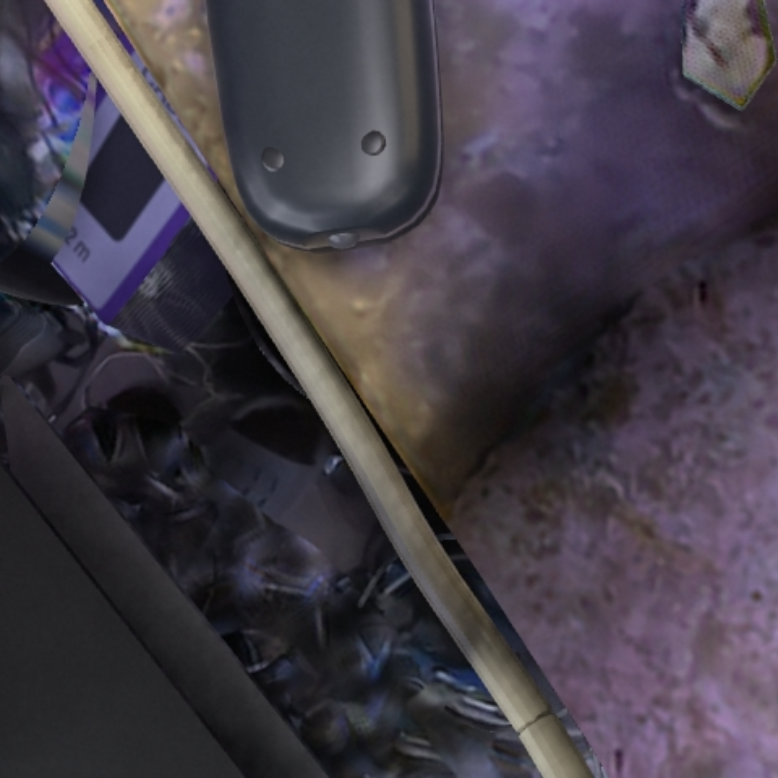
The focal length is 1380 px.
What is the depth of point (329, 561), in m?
1.31
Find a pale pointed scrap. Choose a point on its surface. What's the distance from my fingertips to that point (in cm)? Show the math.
Where the fingertips would meet: at (549, 267), depth ≈ 10.8 cm
Pale pointed scrap: at (715, 28), depth ≈ 22.3 cm
Forward = object depth − fingertip depth = 22.3 − 10.8 = 11.5 cm
Right of the fingertips ≈ 2.9 cm
Down from the fingertips ≈ -4.9 cm
Distance = √(forward² + right² + down²) = √(11.5² + 2.9² + (-4.9)²) = 12.8 cm
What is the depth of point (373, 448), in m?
0.24
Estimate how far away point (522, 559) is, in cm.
21.6
